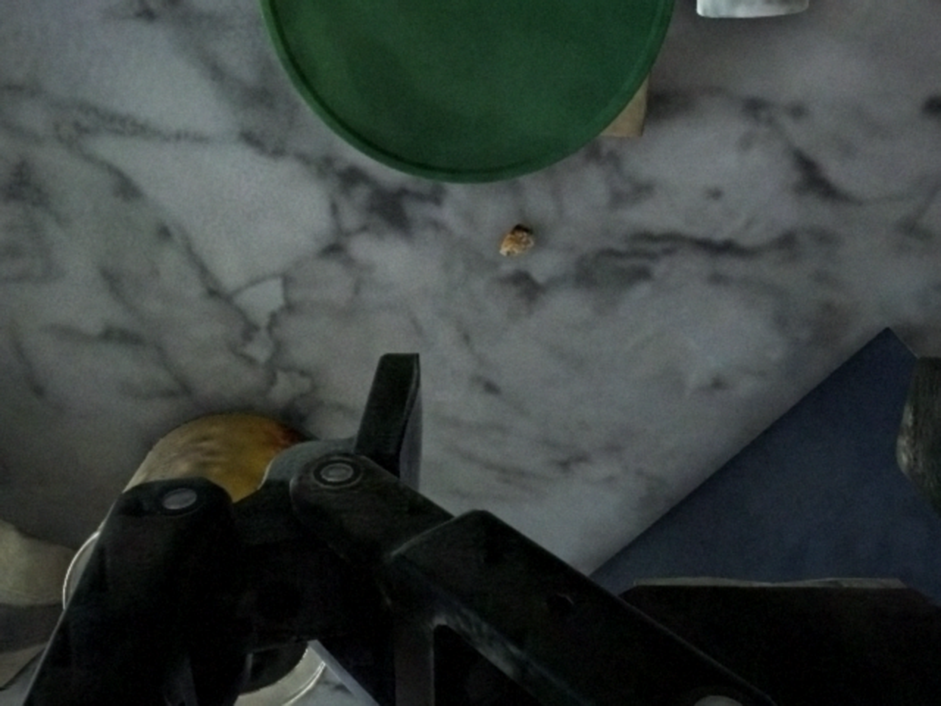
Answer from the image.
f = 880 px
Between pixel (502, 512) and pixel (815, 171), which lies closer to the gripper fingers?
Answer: Pixel (815, 171).
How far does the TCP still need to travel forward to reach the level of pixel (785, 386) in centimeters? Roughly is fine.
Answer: Approximately 12 cm.
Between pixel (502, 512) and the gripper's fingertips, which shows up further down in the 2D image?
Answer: Pixel (502, 512).
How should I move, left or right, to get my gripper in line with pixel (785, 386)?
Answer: Right.
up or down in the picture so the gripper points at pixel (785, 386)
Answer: Down.
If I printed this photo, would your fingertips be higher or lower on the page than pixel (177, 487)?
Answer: Higher.
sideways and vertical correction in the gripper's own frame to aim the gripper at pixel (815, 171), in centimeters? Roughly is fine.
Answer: Right by 7 cm and up by 1 cm.
